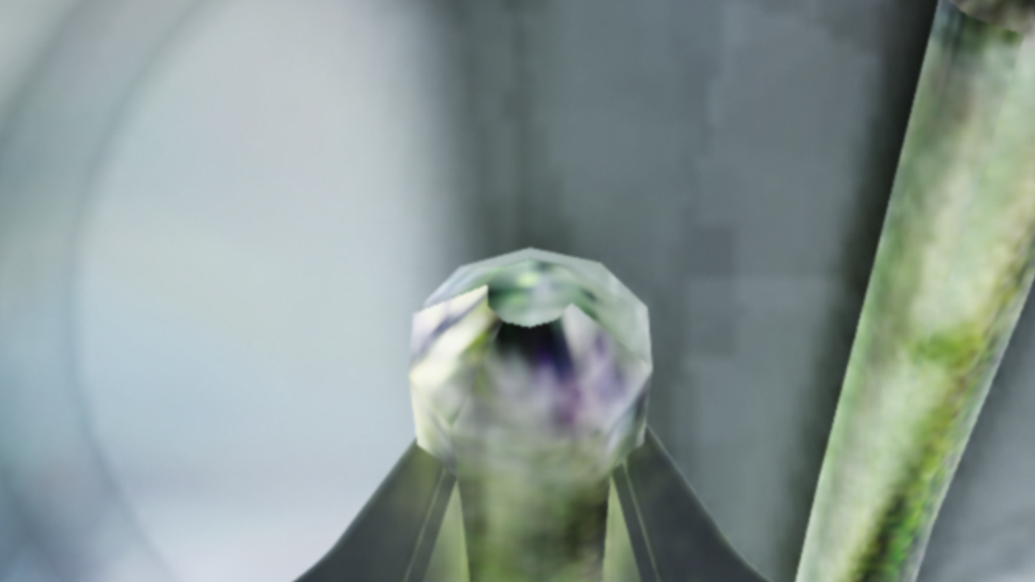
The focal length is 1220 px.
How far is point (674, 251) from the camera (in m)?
0.132
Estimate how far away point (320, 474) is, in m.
0.157
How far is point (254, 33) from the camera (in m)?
0.121
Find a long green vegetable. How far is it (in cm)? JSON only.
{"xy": [945, 213], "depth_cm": 11.1}
